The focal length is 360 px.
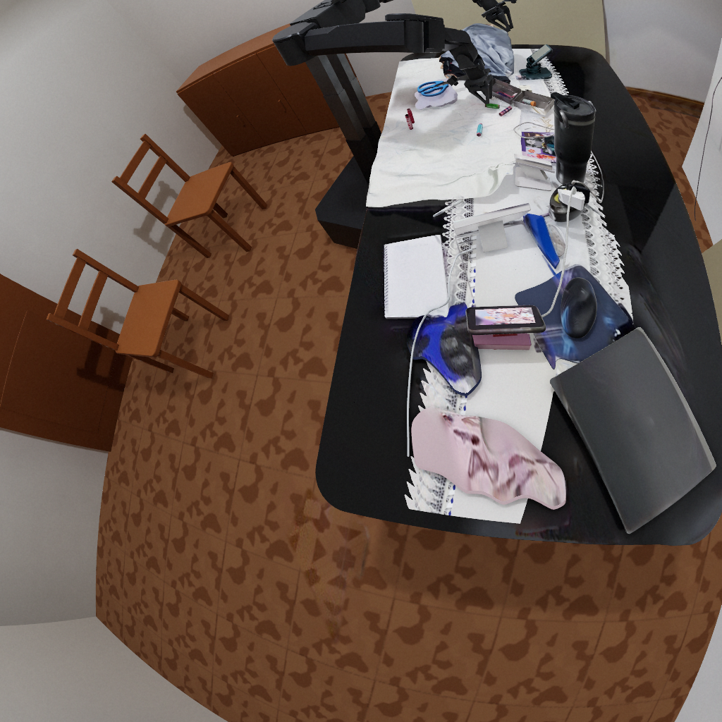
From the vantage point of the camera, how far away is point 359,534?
138.6cm

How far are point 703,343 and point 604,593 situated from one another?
3.500 ft

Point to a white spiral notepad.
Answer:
(410, 283)

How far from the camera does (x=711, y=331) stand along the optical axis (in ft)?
1.698

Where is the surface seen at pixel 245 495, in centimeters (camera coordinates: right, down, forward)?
(-57.4, 66.9, 162.4)

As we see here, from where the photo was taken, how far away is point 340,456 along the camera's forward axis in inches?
29.17

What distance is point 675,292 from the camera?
22.60 inches

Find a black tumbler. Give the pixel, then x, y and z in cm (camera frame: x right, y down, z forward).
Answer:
[577,150], at (49.7, -48.4, 61.2)

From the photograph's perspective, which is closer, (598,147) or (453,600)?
(598,147)

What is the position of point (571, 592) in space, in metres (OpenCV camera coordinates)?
(0.821, 0.904, 1.011)

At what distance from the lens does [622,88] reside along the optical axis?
769 mm

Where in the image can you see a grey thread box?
(498, 86)

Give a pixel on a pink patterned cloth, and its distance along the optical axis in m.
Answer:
(463, 446), 0.639 m

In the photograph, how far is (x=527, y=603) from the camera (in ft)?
3.483

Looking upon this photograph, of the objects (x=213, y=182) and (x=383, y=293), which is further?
(x=213, y=182)

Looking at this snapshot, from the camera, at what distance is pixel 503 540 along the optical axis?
118.4 cm

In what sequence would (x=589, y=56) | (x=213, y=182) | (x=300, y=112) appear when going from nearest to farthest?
(x=589, y=56) < (x=213, y=182) < (x=300, y=112)

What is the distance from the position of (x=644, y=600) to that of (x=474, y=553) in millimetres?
798

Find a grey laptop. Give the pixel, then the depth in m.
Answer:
[646, 464], 0.495 m

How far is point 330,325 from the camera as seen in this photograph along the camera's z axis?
175.2cm

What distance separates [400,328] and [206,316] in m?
1.706

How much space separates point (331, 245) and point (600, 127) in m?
1.476

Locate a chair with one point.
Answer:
(192, 200)
